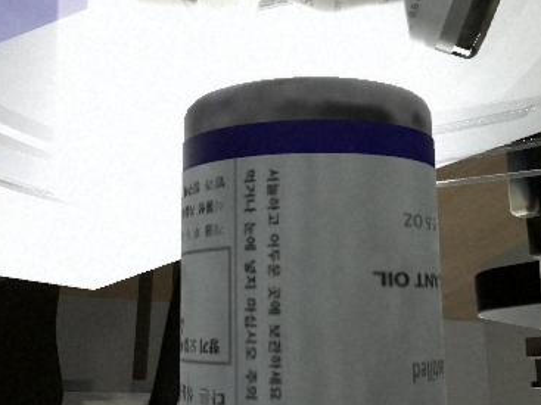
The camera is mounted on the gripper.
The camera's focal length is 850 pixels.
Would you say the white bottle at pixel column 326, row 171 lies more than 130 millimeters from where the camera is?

No

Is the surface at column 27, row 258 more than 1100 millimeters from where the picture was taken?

No

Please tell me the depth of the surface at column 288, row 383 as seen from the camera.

66 millimeters

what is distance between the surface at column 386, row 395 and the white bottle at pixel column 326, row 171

18 millimeters

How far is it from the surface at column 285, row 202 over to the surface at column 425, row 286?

14 millimeters

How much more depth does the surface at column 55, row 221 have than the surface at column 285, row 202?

357 millimeters

